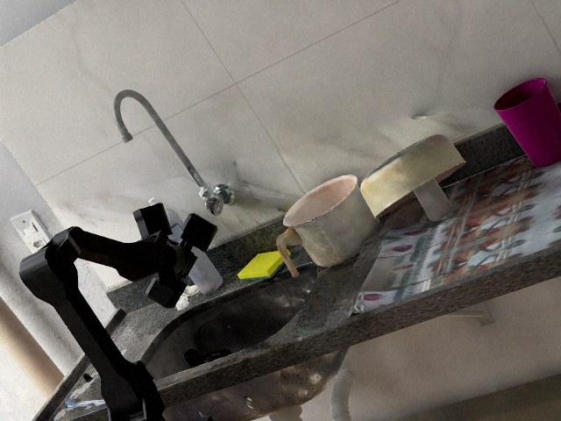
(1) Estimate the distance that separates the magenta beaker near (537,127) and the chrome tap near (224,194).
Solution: Straight line: 71 centimeters.
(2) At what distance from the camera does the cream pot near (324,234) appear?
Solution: I'd estimate 216 centimeters.
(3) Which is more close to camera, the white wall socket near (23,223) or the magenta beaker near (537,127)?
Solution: The magenta beaker is closer to the camera.
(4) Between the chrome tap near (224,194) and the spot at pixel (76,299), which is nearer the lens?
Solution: The spot at pixel (76,299) is closer.
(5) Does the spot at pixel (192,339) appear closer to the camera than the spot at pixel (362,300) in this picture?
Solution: no
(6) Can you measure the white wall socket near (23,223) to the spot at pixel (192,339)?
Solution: Straight line: 51 centimeters.
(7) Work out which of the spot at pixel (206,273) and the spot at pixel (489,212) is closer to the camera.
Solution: Pretty sure it's the spot at pixel (489,212).
